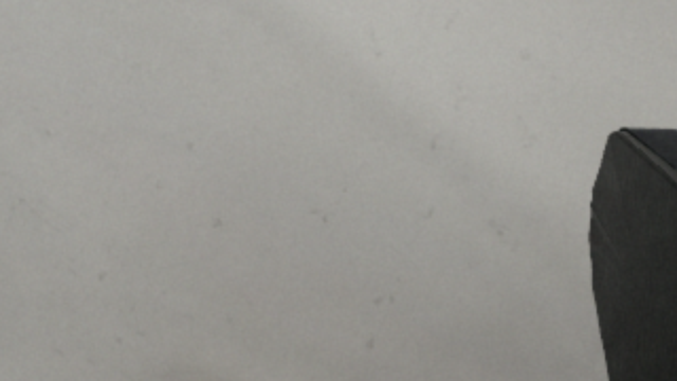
Operator: How far is pixel [297, 231] from where the picture was taken? Roughly is fine.
Robot: 48 cm
Operator: What depth does the camera see pixel [428, 310] at? Roughly is fine.
Robot: 46 cm
Operator: What's the distance from my viewpoint to pixel [64, 320]? Roughly is fine.
Robot: 51 cm
